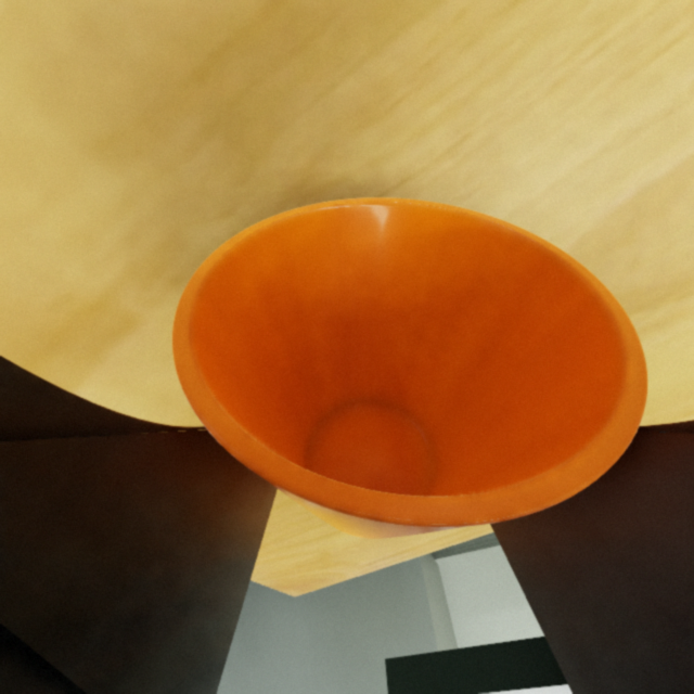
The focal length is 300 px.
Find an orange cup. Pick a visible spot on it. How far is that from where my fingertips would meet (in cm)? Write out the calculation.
Where the fingertips would meet: at (369, 436), depth ≈ 10.7 cm
Orange cup: at (386, 418), depth ≈ 12.6 cm
Forward = object depth - fingertip depth = 12.6 - 10.7 = 1.9 cm
Right of the fingertips ≈ 0.8 cm
Down from the fingertips ≈ -0.2 cm
Distance = sqrt(forward^2 + right^2 + down^2) = sqrt(1.9^2 + 0.8^2 + (-0.2)^2) = 2.1 cm
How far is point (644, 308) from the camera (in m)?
0.13
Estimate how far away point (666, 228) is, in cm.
11.4
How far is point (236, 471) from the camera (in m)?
0.06
